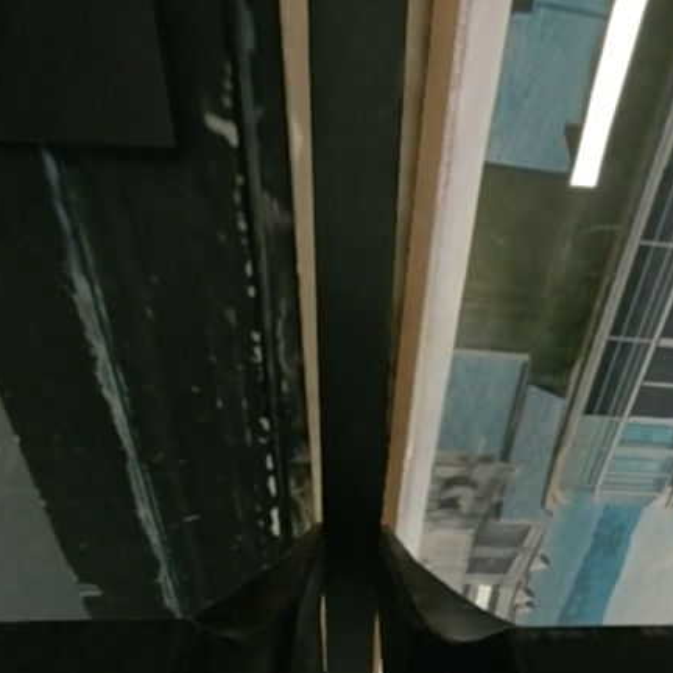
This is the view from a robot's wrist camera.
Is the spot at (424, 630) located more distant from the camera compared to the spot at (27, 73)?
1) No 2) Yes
1
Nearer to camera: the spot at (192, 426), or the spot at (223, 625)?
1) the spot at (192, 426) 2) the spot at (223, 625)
2
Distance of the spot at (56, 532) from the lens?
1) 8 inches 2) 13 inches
1
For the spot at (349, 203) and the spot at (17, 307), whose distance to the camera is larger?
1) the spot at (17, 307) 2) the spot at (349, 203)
1
